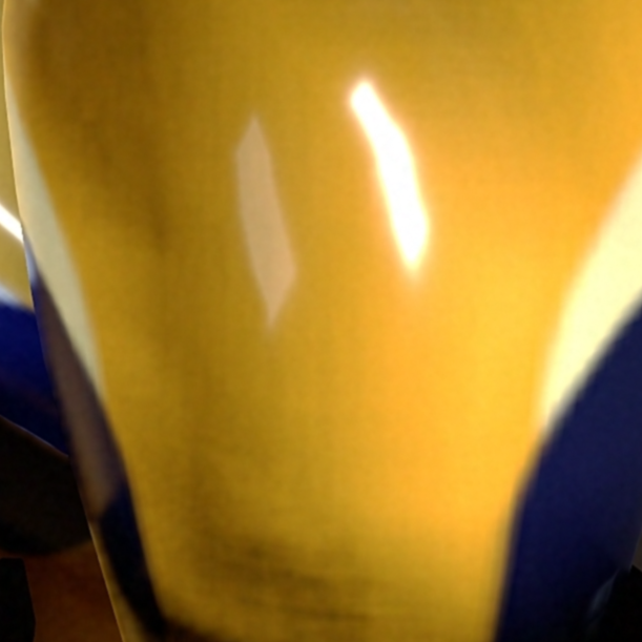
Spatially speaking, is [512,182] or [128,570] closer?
[512,182]

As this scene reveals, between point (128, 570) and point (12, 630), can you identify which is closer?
point (128, 570)

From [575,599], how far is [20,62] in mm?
65

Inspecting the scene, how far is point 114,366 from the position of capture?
6.2 cm

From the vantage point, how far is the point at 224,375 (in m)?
0.056

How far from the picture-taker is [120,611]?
0.086 m

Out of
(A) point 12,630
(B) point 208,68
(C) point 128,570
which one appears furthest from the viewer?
(A) point 12,630

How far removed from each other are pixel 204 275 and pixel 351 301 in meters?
0.010

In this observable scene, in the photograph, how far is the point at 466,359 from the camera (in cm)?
5.5

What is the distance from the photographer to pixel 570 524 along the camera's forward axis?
0.066 metres

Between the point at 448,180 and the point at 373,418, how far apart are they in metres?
0.017

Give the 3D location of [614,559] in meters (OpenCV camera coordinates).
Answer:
(0.027, 0.022, 0.075)

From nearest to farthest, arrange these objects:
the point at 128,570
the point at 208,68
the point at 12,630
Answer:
the point at 208,68
the point at 128,570
the point at 12,630

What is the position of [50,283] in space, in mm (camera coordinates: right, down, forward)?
(-22, -3, 65)

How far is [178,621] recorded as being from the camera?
74 millimetres

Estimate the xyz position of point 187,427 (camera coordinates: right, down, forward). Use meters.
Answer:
(-0.010, 0.008, 0.060)

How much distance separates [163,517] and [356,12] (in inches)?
1.70

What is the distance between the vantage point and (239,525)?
0.063 m

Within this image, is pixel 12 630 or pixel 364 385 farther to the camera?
pixel 12 630

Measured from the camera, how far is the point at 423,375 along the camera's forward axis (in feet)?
0.180

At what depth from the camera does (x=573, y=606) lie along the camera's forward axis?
73 mm

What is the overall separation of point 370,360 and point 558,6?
2.5cm
